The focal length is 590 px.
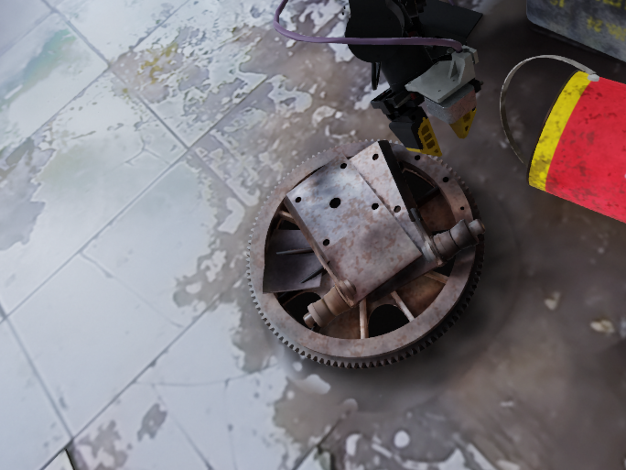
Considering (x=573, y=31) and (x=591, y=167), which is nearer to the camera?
(x=591, y=167)

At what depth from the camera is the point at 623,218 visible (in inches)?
26.01

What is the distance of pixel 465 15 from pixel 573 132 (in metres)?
0.367

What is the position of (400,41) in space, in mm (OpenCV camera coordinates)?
(82, -180, 537)

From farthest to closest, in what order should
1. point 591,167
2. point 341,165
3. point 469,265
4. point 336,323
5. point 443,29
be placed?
point 443,29, point 341,165, point 336,323, point 469,265, point 591,167

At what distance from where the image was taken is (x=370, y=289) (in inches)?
28.28

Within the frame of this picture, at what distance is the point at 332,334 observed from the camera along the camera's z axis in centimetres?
75.5

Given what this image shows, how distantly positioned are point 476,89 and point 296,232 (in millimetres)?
321

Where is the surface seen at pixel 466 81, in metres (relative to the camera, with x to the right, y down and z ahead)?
(0.161, -0.161, 0.604)

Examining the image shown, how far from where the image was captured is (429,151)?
0.694 meters

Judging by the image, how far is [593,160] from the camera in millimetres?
634

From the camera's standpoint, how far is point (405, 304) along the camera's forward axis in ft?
2.431

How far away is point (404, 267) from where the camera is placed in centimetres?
71.3

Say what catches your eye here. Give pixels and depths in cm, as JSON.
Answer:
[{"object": "dark curved metal plate", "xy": [286, 269], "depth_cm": 79.6}, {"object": "red can", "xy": [607, 160], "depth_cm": 62.6}, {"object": "rusty metal bracket", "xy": [372, 235], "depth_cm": 73.4}]

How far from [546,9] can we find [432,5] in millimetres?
191

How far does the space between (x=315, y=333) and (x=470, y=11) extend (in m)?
0.570

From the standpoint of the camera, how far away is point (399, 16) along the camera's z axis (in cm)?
57.8

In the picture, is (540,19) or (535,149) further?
(540,19)
